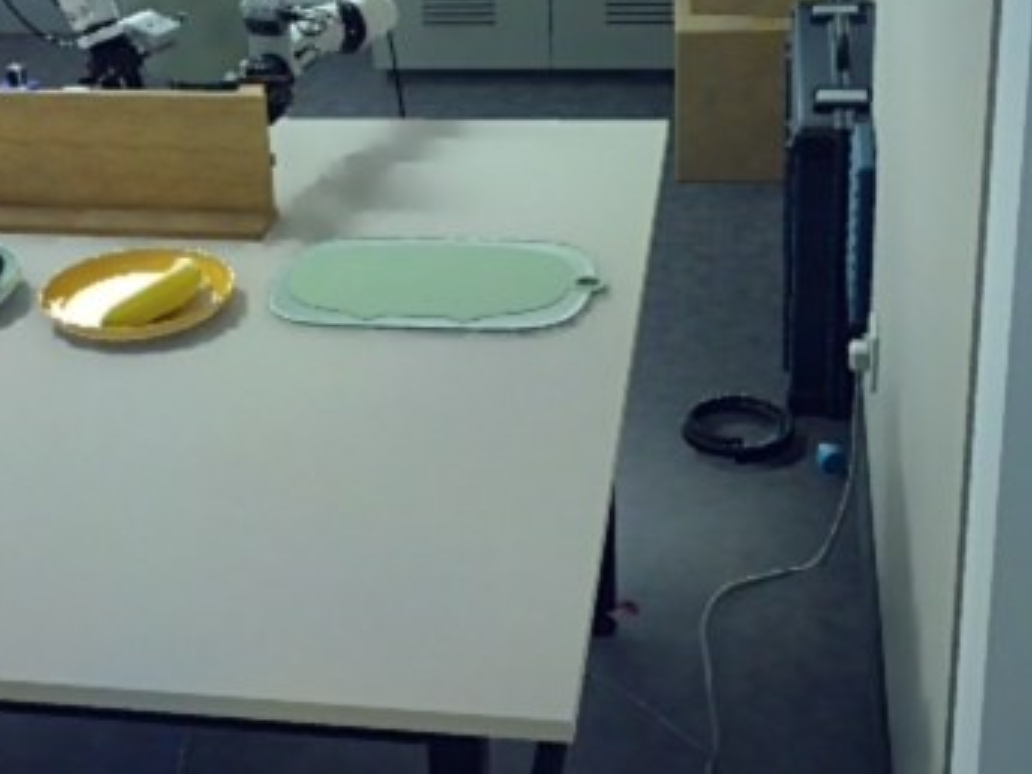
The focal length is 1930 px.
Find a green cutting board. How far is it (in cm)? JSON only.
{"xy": [553, 283], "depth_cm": 194.7}
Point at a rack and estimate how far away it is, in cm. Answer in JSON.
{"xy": [121, 169], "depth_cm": 217.8}
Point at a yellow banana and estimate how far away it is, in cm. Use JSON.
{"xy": [190, 280], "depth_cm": 195.9}
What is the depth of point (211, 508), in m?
1.60
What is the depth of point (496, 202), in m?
2.17
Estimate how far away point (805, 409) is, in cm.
314.2
